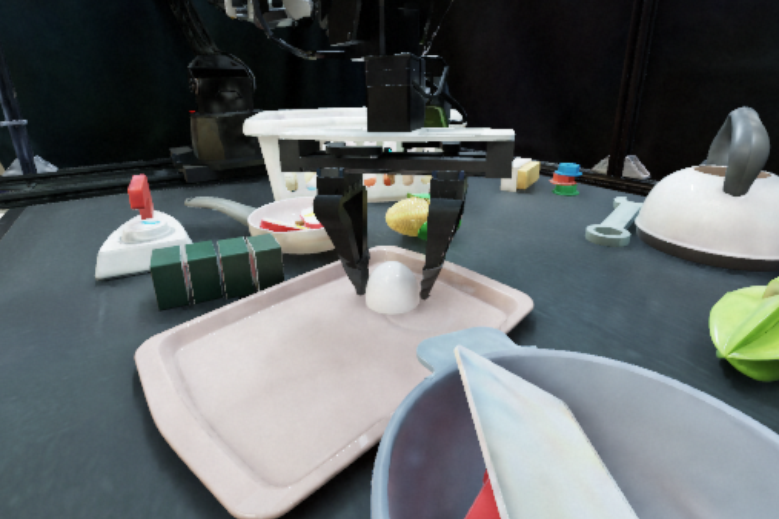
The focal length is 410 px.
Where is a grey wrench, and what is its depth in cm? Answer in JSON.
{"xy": [618, 232], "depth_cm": 39.8}
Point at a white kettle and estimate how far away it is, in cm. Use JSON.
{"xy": [752, 211], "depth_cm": 32.1}
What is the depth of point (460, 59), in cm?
81.4
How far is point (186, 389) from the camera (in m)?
0.214
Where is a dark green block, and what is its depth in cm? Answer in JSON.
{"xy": [169, 272], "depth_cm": 28.8}
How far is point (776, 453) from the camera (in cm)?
11.3
